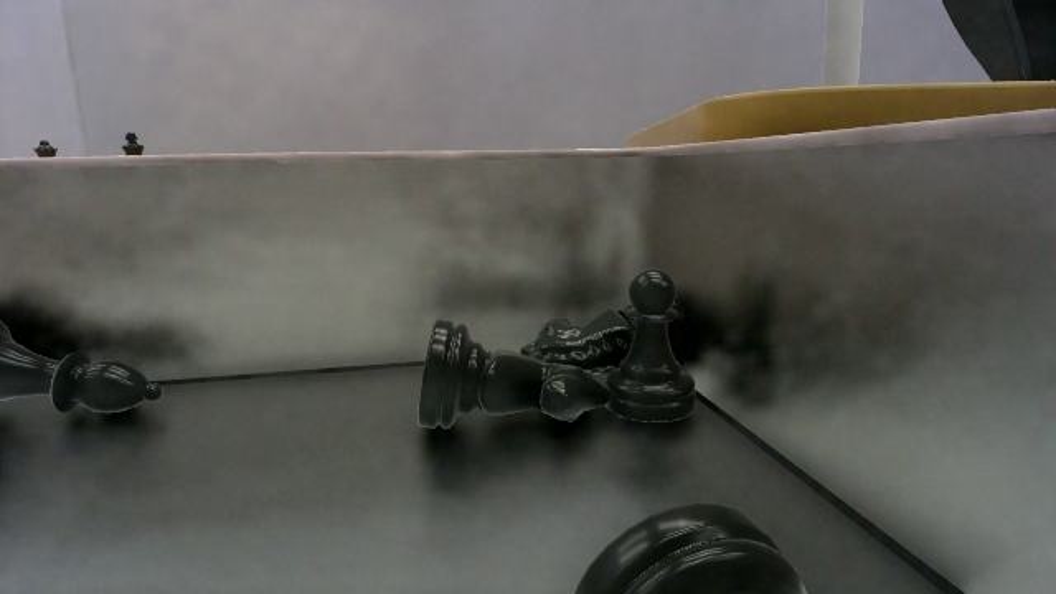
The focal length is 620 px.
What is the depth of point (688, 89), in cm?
59.6
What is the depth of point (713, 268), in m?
0.107
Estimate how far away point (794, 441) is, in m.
0.087
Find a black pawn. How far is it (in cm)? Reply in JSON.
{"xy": [657, 386], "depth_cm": 10.4}
